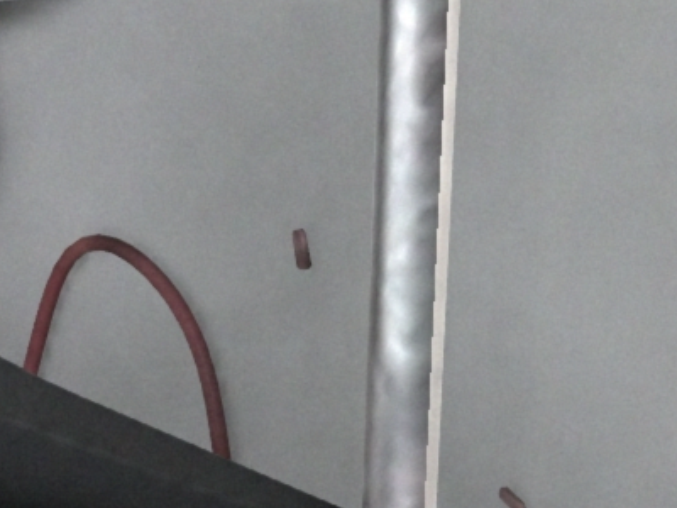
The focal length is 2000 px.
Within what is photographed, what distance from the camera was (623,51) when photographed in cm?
26.0

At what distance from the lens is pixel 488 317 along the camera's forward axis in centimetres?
28.6

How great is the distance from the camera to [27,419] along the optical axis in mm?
153

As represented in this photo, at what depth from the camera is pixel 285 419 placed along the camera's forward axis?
32.1cm

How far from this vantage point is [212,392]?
1.077 ft

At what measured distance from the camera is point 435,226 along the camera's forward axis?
0.133 metres
